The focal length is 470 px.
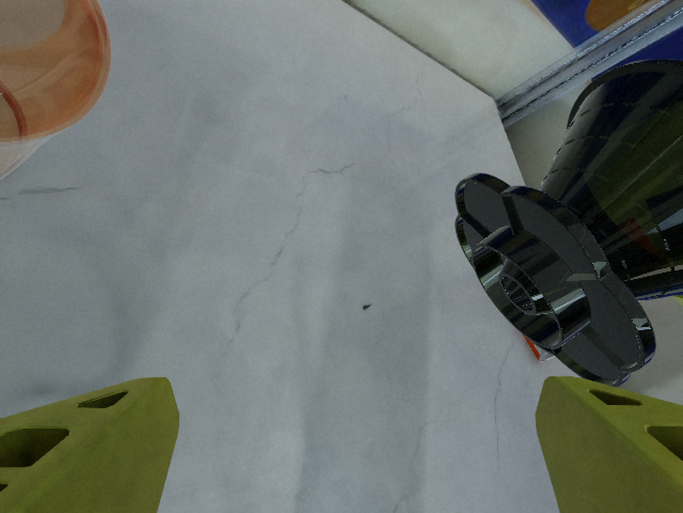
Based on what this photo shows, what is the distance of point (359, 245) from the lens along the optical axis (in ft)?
1.24

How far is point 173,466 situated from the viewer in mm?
218

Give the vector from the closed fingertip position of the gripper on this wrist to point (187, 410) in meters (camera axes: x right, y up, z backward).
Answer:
(-0.080, -0.049, -0.134)

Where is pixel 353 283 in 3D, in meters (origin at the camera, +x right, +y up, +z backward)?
(0.009, -0.021, -0.355)

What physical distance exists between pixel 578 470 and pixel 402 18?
603 millimetres

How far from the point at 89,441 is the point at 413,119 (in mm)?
513

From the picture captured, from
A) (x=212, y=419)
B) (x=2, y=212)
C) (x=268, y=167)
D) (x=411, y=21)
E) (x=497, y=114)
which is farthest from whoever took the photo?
(x=497, y=114)

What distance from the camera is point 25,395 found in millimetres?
189

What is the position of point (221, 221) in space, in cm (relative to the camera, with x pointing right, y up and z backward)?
(-7.4, 2.1, -29.0)

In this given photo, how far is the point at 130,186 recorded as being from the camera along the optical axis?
0.26 metres

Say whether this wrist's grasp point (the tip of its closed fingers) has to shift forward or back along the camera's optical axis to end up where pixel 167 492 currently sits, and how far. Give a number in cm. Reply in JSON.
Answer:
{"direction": "forward", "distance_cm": 11.4}

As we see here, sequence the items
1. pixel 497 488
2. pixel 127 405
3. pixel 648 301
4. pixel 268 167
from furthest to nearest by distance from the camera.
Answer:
pixel 648 301 → pixel 497 488 → pixel 268 167 → pixel 127 405

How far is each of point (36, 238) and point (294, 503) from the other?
0.18 m

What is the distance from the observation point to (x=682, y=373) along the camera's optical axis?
619 millimetres

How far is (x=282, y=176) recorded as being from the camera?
13.52 inches

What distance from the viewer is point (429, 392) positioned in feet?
1.21

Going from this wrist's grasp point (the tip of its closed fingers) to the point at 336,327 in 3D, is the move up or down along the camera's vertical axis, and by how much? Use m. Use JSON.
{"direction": "down", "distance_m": 0.022}

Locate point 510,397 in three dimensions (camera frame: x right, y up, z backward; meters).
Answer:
(0.163, -0.135, -0.453)

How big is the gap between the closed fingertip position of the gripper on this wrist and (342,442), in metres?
0.21

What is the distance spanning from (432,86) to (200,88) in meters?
0.38

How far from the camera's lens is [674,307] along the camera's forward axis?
0.63m

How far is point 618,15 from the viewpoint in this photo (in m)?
0.66

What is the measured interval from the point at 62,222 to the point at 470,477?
13.01 inches

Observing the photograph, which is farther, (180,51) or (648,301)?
(648,301)

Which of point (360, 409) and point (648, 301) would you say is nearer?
point (360, 409)

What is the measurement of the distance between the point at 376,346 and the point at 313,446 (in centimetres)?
9.3
